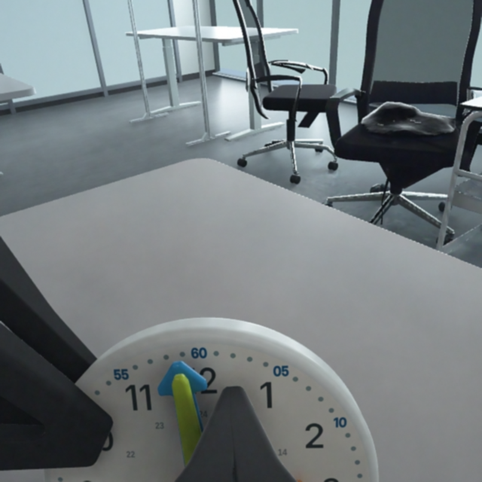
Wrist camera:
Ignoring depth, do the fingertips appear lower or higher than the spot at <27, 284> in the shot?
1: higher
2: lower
2
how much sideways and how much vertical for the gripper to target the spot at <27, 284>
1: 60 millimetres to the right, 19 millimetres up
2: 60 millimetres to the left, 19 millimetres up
2
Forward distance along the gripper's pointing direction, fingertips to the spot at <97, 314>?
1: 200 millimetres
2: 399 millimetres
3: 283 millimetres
3
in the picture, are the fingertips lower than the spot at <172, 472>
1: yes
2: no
2
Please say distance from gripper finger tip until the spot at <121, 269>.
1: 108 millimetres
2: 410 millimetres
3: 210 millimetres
2
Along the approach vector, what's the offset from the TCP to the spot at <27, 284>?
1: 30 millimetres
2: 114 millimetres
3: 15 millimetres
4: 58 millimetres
1
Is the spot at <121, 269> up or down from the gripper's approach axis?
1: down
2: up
1
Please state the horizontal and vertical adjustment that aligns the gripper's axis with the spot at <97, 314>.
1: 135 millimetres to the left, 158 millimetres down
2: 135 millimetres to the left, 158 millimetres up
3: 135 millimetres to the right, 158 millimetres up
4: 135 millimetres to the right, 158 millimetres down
1
